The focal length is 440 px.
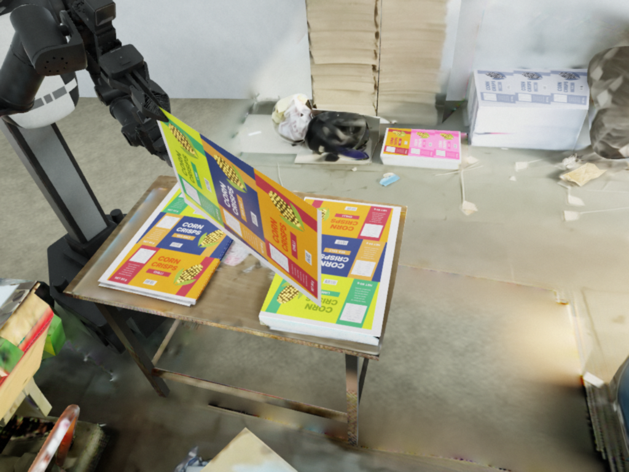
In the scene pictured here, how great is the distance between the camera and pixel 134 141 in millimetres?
1408

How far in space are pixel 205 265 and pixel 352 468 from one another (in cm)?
90.2

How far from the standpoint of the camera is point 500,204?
2468mm

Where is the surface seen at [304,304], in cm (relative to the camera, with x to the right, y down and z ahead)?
(-2.6, 17.8, 113.9)

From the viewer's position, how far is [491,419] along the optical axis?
1.634 metres

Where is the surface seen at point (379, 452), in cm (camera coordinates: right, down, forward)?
(23.6, 77.9, 157.9)

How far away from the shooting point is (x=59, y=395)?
1819 millimetres

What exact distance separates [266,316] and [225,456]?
13.95 inches

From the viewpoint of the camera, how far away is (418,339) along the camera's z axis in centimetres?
189.3

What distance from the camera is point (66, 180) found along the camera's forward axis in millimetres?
1703

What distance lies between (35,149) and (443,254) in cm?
182.8

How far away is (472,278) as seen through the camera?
2108 mm

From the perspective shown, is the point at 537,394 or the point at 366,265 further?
the point at 537,394

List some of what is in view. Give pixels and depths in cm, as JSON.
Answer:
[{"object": "white plastic bag", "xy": [299, 116], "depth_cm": 299.3}, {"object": "red rail", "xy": [64, 425], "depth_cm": 93.8}, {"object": "printed sheet", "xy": [200, 174], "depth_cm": 97.5}]

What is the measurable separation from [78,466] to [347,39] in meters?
2.626

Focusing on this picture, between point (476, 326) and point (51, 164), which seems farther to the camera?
point (476, 326)

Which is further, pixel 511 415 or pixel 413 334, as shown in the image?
pixel 413 334

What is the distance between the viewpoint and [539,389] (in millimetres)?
1701
